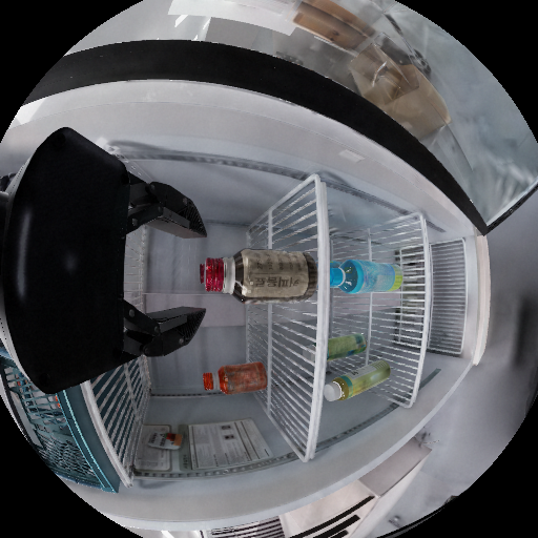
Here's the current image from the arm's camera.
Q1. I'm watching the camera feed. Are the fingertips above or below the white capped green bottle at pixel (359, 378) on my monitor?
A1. above

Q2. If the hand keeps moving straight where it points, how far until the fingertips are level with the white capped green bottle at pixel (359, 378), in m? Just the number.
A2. 0.200

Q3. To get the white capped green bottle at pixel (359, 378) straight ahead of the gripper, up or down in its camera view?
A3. down

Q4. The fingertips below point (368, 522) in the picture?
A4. no

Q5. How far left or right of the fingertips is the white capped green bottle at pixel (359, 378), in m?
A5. 0.241 to the right

